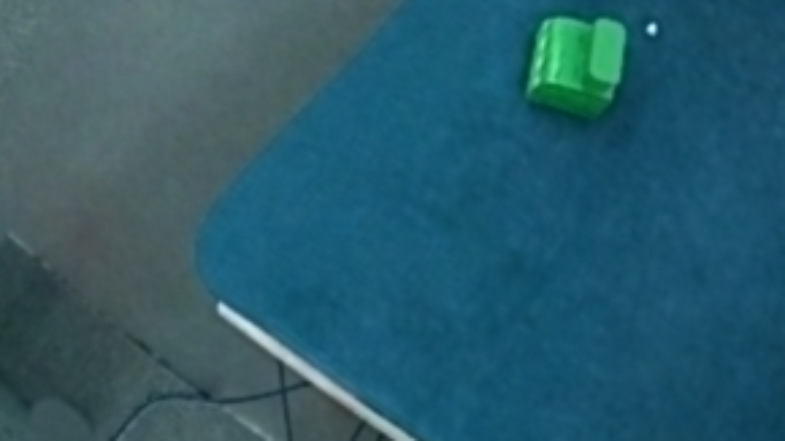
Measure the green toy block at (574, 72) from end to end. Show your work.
Physical size ~ 7.4 cm
Edges: (568, 110), (584, 22)
Size in pixels = sqrt((584 - 568)**2 + (110 - 22)**2) = 89 px
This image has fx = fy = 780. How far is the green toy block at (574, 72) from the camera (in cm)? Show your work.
Distance from the camera = focal length * physical size / size in pixels = 780 * 7.4 / 89 = 64.9 cm
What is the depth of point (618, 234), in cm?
61.1
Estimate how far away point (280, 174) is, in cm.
54.4
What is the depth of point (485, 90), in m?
0.610
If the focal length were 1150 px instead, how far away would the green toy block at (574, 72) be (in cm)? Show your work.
Distance from the camera = focal length * physical size / size in pixels = 1150 * 7.4 / 89 = 95.6 cm
